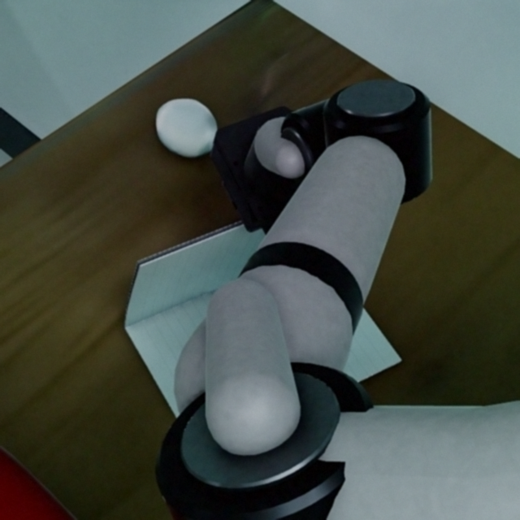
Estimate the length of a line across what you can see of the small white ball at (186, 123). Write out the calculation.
Actual size ≈ 5.9 cm
Endpoints: (186, 99), (186, 156)
Size in the image = 156 - 99 = 57 px
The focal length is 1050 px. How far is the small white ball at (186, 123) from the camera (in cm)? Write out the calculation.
Depth = focal length × actual size / size in the image = 1050 × 5.9 / 57 = 108.7 cm
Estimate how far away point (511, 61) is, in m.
1.073
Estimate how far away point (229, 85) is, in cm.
117.6
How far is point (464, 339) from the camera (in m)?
0.994
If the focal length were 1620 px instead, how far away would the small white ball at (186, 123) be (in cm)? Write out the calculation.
Depth = focal length × actual size / size in the image = 1620 × 5.9 / 57 = 167.7 cm
